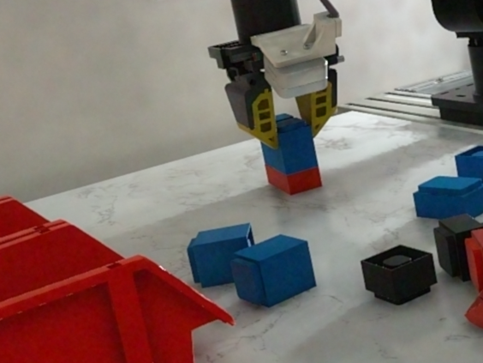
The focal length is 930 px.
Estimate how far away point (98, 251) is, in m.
0.569
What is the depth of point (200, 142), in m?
1.164
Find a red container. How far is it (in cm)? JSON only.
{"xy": [71, 303], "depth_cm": 45.5}
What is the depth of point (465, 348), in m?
0.473
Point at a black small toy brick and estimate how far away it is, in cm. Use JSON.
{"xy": [410, 278], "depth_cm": 54.1}
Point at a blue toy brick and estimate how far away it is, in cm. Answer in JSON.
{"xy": [300, 155], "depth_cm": 82.5}
